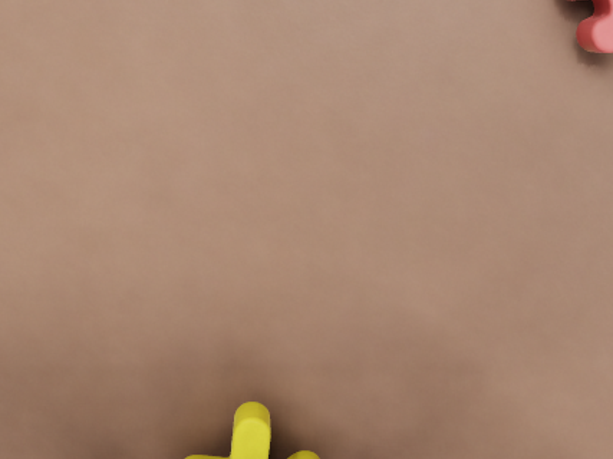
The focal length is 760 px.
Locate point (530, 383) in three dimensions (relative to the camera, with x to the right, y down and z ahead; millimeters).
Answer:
(50, 33, 159)

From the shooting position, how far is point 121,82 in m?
0.14

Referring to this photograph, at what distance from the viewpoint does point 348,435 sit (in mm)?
159

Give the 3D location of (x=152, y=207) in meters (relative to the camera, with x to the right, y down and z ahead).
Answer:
(-0.030, -0.005, 0.144)

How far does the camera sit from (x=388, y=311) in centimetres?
15.3

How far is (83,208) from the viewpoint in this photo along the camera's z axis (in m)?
0.14

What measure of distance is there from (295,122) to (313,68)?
0.036ft

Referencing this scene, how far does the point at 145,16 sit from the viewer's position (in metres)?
0.14

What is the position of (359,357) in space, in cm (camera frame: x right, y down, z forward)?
(1.1, 2.6, 15.5)

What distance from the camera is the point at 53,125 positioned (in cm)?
13.9

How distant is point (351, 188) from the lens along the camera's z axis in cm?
14.6

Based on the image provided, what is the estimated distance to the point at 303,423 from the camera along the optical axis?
158 millimetres

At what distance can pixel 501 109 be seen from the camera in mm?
144
